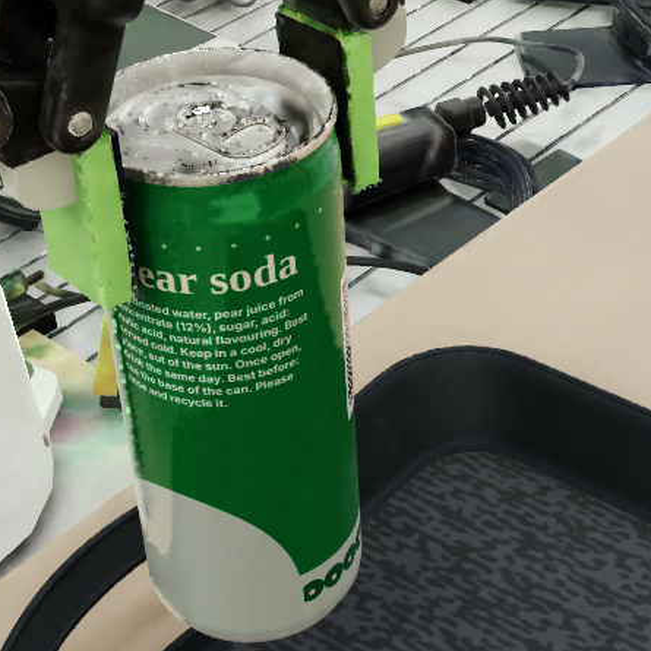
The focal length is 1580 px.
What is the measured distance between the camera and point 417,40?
3.436ft

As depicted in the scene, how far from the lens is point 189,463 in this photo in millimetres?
339

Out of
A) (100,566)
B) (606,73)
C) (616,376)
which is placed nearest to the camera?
(100,566)

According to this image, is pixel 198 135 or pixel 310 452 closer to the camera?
pixel 198 135

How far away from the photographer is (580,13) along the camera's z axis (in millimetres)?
1066

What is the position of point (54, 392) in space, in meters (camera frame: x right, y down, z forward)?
(-0.125, 0.031, 0.731)

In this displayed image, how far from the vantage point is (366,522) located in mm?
482

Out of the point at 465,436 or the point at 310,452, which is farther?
the point at 465,436

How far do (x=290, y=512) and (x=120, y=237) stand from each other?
0.271 ft

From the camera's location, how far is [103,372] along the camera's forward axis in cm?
72.2

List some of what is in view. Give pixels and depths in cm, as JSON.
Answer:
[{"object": "green soda can", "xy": [218, 486], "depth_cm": 34.1}]

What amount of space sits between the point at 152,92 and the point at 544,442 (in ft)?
0.71

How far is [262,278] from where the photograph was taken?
31.0 centimetres

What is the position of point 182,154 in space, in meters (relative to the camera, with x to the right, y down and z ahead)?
(-0.028, -0.033, 0.307)

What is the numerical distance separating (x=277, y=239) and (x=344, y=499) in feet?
0.27

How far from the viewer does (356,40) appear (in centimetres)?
31.6

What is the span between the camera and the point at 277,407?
1.083 ft

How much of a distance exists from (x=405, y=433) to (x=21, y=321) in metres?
0.30
